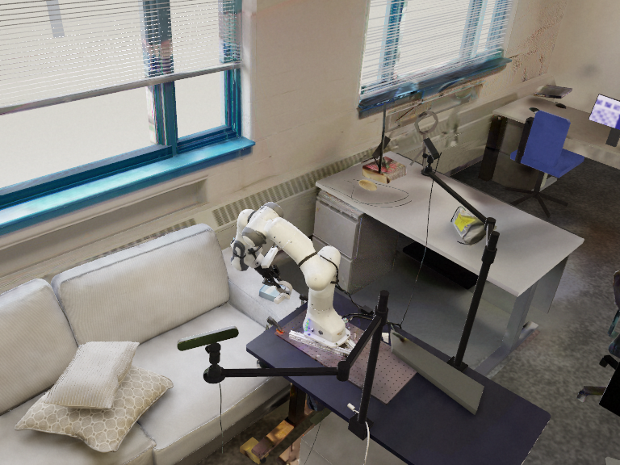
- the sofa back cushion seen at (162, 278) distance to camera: 10ft.
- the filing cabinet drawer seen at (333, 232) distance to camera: 13ft.
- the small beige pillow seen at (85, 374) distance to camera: 8ft.
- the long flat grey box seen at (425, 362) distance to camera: 8ft.
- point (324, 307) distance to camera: 9ft.
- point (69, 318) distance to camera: 9ft.
